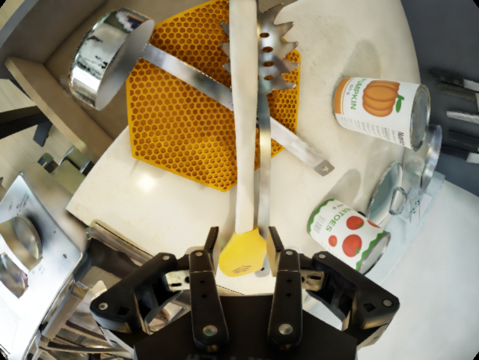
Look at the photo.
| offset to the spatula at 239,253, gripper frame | 0.3 cm left, 5.1 cm down, 5.6 cm forward |
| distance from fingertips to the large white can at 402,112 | 19.3 cm |
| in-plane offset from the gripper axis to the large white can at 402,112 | 15.8 cm right, 11.1 cm up |
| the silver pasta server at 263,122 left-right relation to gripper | right |
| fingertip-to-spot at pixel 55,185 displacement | 20.0 cm left, 3.9 cm up, 0.5 cm forward |
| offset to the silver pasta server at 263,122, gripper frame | 1.7 cm right, 8.9 cm up, 2.3 cm forward |
